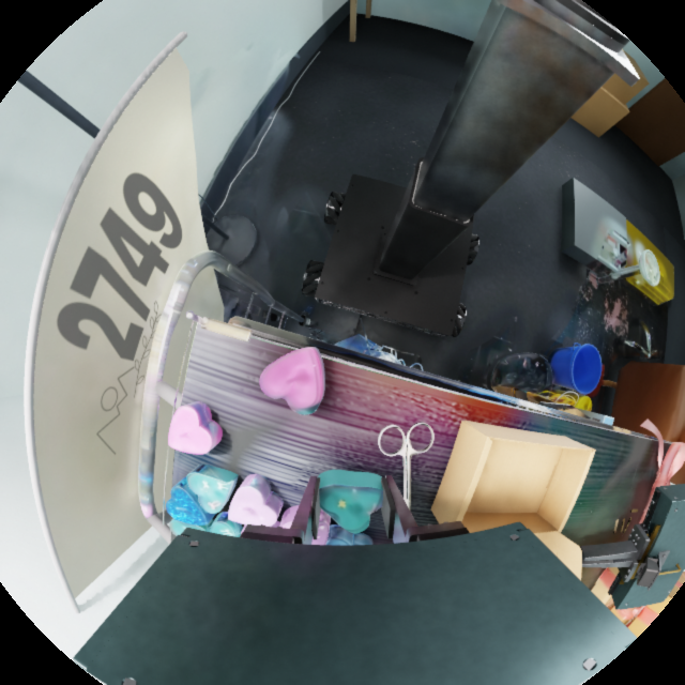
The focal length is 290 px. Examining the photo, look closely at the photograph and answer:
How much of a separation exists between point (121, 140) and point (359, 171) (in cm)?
141.5

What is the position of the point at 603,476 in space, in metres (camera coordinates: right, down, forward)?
(0.305, 0.157, 0.211)

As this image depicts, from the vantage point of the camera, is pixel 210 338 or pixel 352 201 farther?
pixel 352 201

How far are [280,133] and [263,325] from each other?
1650mm

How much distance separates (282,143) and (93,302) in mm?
1581

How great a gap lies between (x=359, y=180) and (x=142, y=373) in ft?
3.58

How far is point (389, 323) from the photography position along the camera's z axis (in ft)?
4.34

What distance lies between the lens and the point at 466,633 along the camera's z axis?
4.5 centimetres

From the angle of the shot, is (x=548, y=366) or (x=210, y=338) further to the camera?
(x=548, y=366)

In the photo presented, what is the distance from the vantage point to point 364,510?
167 millimetres

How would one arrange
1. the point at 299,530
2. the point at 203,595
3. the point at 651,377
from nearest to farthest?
the point at 203,595 < the point at 299,530 < the point at 651,377

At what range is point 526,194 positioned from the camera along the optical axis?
1324 mm

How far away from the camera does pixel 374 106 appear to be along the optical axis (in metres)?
1.33

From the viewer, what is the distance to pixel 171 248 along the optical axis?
284 millimetres

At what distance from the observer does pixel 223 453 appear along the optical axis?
0.21m

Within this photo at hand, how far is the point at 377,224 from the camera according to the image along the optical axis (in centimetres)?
105.9

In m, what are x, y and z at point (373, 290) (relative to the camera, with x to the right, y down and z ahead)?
(0.114, -0.194, 1.059)

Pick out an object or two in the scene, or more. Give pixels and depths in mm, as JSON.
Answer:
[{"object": "teal heart candle", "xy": [346, 506], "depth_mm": 167}, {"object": "grey yellow box", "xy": [584, 241], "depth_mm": 1184}, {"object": "pink heart candle", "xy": [288, 380], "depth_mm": 189}, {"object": "lilac heart candle", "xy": [263, 508], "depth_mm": 189}, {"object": "blue plastic bucket", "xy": [581, 369], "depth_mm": 1220}]
